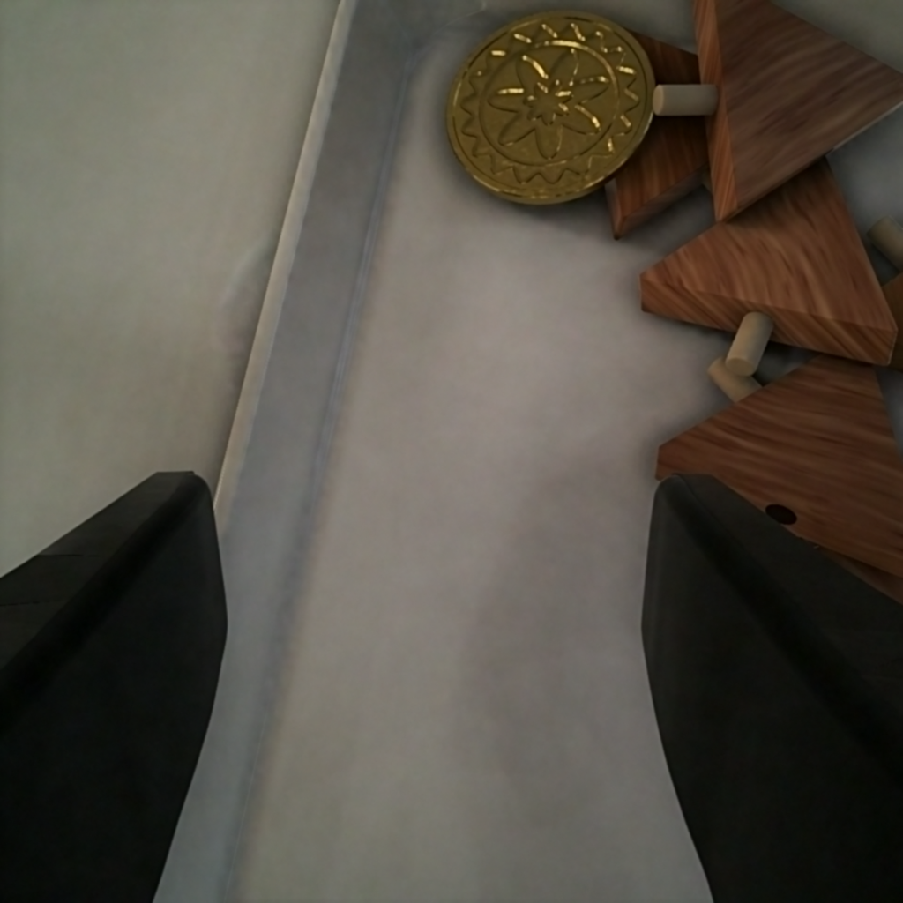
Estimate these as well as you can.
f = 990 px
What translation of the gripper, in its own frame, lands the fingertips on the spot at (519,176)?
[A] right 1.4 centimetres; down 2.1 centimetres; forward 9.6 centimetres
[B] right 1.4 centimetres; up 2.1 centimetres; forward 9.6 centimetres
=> [B] right 1.4 centimetres; up 2.1 centimetres; forward 9.6 centimetres
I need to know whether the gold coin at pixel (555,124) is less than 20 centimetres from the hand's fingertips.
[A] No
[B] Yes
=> [B] Yes
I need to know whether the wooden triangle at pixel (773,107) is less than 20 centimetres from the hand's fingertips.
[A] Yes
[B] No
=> [A] Yes
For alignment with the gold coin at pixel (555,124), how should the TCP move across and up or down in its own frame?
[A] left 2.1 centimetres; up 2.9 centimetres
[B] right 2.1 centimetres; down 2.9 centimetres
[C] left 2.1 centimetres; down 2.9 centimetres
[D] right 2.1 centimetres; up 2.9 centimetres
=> [D] right 2.1 centimetres; up 2.9 centimetres
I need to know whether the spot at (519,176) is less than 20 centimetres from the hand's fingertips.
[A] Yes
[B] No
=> [A] Yes
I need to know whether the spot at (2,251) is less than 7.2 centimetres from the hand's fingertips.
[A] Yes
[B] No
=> [B] No
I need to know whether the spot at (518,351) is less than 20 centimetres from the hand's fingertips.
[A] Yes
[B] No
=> [A] Yes
